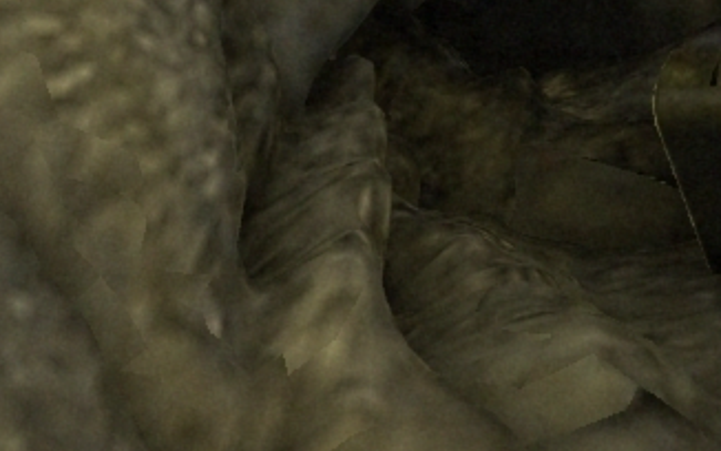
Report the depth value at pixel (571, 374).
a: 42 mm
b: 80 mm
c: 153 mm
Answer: c
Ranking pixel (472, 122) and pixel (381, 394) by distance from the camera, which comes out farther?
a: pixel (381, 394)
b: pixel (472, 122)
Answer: b
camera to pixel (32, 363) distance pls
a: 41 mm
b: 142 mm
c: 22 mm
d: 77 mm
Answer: b
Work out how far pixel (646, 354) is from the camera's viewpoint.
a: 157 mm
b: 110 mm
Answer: a
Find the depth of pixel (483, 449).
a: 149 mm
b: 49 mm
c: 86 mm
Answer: a
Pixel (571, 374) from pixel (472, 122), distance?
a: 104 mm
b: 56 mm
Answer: a
